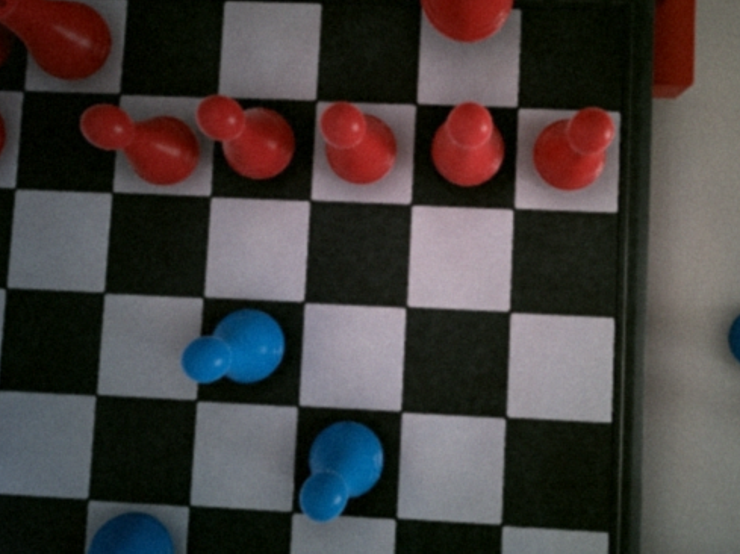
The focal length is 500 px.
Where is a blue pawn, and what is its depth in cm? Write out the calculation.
Position in the image: (333, 466)
Opposite edges: (311, 446), (359, 494)
Size in the image = √((359 - 311)² + (494 - 446)²) = 68 px
Real size ≈ 1.3 cm
Distance from the camera = focal length × real size / size in the image = 500 × 1.3 / 68 = 9.6 cm
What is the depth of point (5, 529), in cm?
10.5
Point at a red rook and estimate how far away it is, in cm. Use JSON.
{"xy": [55, 49], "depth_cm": 10.1}
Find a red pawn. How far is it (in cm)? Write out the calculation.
Position in the image: (170, 161)
Opposite edges: (84, 135), (199, 157)
Size in the image = √((199 - 84)² + (157 - 135)²) = 117 px
Real size ≈ 2.2 cm
Distance from the camera = focal length × real size / size in the image = 500 × 2.2 / 117 = 9.4 cm
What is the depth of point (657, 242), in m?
0.12
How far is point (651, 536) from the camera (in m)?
0.12
